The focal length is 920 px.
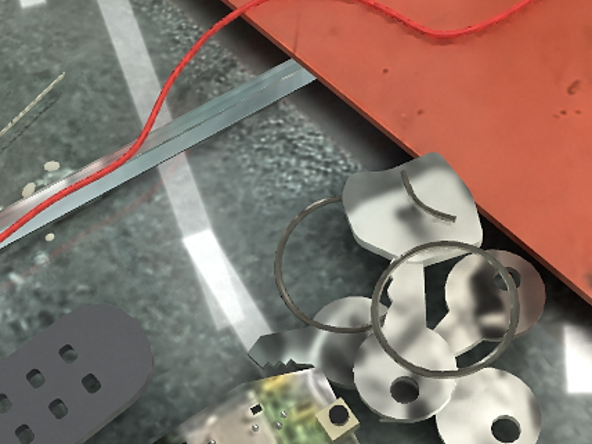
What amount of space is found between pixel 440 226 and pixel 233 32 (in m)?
0.089

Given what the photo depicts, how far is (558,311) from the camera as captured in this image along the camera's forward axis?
0.194m

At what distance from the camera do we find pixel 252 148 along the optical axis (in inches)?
8.81

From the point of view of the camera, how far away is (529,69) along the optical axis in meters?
0.209

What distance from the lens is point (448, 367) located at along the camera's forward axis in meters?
0.173

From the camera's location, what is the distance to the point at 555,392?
18.5 centimetres

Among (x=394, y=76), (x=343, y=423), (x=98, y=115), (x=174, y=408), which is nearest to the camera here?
(x=343, y=423)

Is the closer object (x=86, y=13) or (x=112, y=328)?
(x=112, y=328)

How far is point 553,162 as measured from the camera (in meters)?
0.196

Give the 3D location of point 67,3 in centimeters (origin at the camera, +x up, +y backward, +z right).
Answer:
(6.1, -25.6, -6.4)

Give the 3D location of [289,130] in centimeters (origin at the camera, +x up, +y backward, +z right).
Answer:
(2.2, -22.5, -0.2)

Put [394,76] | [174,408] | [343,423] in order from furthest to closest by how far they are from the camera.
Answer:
[394,76], [174,408], [343,423]

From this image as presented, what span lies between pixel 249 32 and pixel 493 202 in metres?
0.087

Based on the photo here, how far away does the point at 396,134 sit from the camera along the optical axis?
0.204 meters

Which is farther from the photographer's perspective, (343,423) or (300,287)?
(300,287)

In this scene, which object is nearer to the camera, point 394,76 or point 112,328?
point 112,328

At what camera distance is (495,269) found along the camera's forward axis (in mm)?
179

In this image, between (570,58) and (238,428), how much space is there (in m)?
0.111

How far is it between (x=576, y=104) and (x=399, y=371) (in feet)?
0.244

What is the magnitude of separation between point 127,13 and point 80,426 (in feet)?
0.418

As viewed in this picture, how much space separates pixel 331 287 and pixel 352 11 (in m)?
0.069

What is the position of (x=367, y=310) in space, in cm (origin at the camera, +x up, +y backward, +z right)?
(-1.8, -18.8, 1.5)

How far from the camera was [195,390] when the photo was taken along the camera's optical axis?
0.635ft
